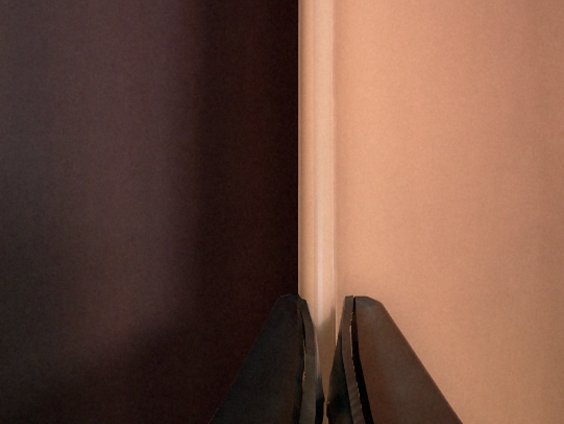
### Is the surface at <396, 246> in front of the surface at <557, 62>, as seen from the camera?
Yep

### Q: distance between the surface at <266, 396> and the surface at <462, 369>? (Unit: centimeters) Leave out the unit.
5.4

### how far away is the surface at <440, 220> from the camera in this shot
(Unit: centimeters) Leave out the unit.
12.5

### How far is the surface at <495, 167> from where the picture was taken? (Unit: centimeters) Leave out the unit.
13.1

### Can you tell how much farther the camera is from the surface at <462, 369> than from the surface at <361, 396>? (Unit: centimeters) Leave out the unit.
4.5

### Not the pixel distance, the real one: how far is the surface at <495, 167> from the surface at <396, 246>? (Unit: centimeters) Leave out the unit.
2.3

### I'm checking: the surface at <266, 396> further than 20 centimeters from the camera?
Nope

